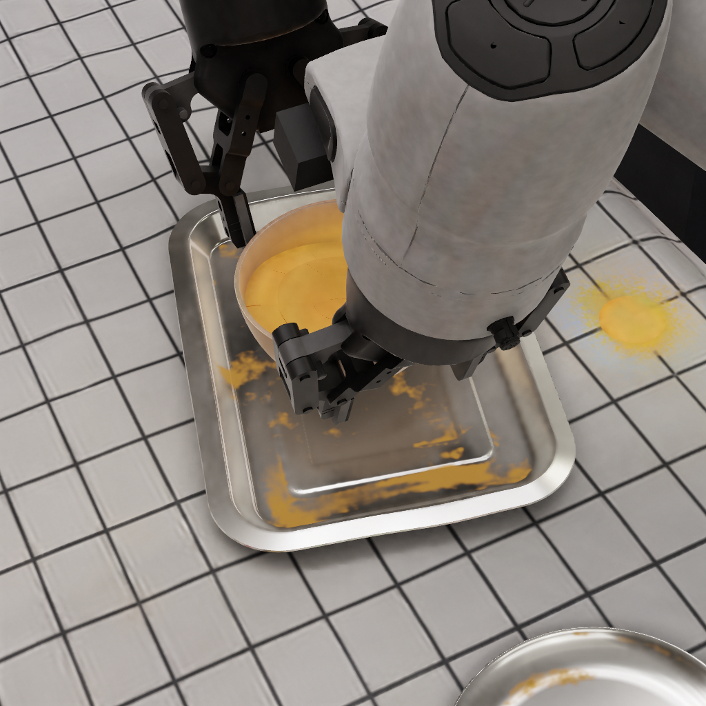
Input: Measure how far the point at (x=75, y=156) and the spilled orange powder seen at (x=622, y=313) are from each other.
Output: Approx. 36.5 centimetres.
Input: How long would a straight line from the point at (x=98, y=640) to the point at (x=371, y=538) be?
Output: Approx. 14.2 centimetres.
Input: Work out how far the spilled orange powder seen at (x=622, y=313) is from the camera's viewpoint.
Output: Approx. 79.6 centimetres.
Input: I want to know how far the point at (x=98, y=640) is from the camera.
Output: Approx. 67.6 centimetres.
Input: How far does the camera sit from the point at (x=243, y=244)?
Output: Approx. 79.0 centimetres.
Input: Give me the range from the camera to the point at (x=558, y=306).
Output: Approx. 80.6 centimetres.
